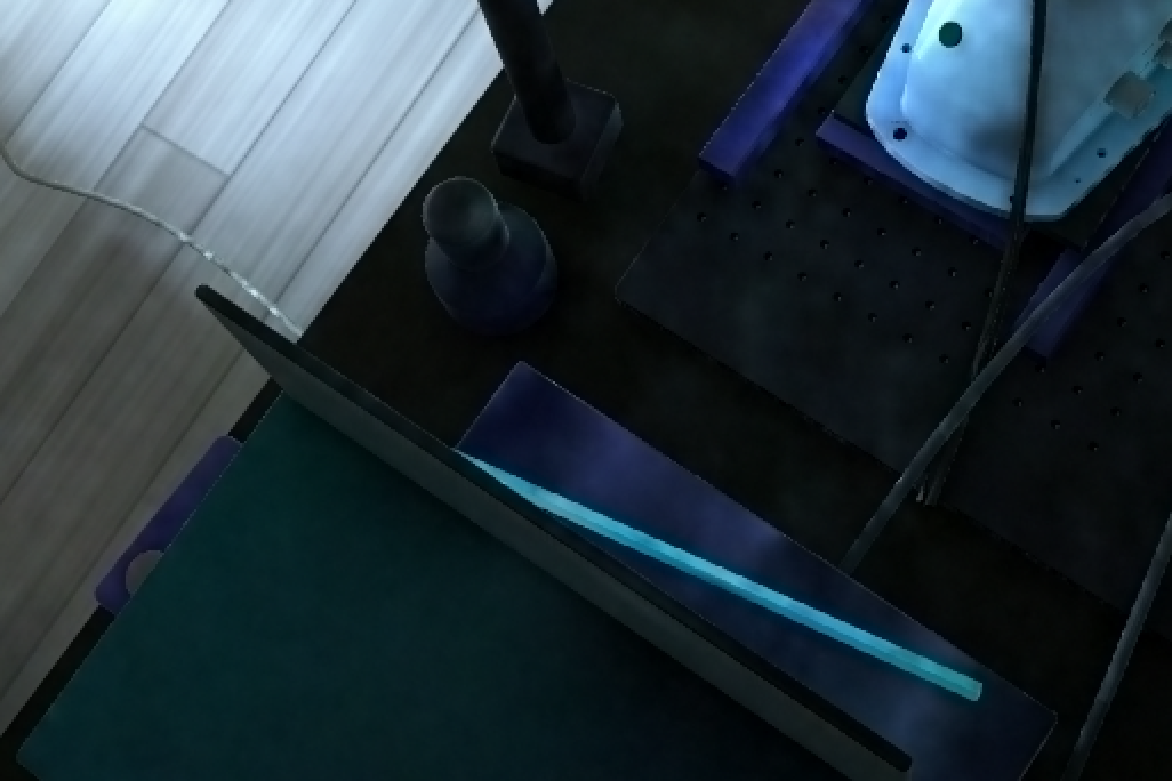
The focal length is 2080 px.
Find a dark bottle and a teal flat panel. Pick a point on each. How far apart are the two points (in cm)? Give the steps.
Dark bottle: pixel (480, 240), depth ≈ 121.9 cm
Teal flat panel: pixel (273, 592), depth ≈ 115.9 cm
Gap across the image ≈ 22.9 cm
Depth gap = 121.9 - 115.9 = 6.0 cm
Total distance = √(gap across the image² + depth gap²) = √(22.9² + 6.0²) = 23.7 cm
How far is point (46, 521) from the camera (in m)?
2.121
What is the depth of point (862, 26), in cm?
133.6
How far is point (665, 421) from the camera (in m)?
1.290
